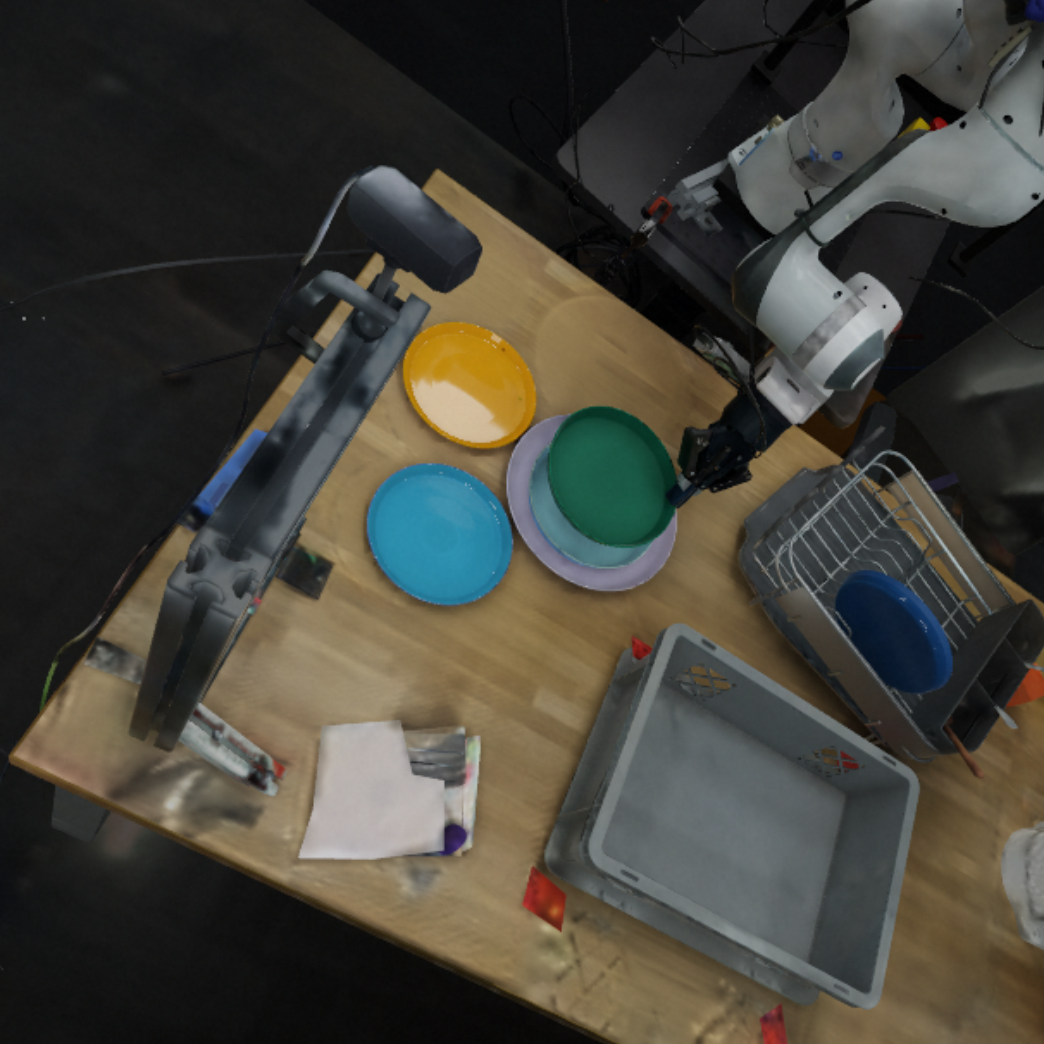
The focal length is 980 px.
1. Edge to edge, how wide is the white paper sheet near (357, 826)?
Maybe 13.0 cm.
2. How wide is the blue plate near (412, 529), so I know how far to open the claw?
Probably around 17.7 cm.
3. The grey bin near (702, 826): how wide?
Roughly 41.1 cm.
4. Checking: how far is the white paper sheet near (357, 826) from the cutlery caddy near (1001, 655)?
My estimate is 89.5 cm.
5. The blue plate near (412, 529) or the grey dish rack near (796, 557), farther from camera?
The grey dish rack is the more distant one.
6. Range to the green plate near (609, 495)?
Roughly 121.0 cm from the viewpoint.
